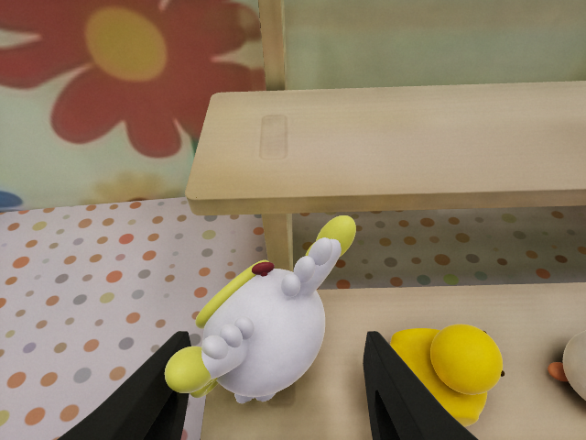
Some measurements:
Input: How distant is pixel 325,356 from the wooden display shelf at 425,159? Answer in a sentence.
Output: Between the wooden display shelf at 425,159 and pixel 325,356, the distance is 8.3 cm.
Input: Any idea how far pixel 516,234 is from pixel 363,118? Answer in a sentence.
Output: Between pixel 516,234 and pixel 363,118, the distance is 16.7 cm.
Input: what is distance of the wooden display shelf at 425,159 to the camera
Answer in a sentence.
Output: The wooden display shelf at 425,159 is at a depth of 12.0 cm.
Input: Check if pixel 283,272 is closer to camera than pixel 289,103.
Output: yes
Input: how far away is pixel 583,412 from the camera in this shot
Answer in a sentence.
Output: From where the picture was taken, pixel 583,412 is about 12.1 cm away.
Input: Please estimate how far pixel 583,412 lies from pixel 303,312. Answer in a sentence.
Output: As the crow flies, pixel 583,412 to pixel 303,312 is 11.2 cm.
Input: At what distance from the camera does pixel 303,312 appear? Answer in a sentence.
Output: Pixel 303,312 sits 9.2 cm from the camera.
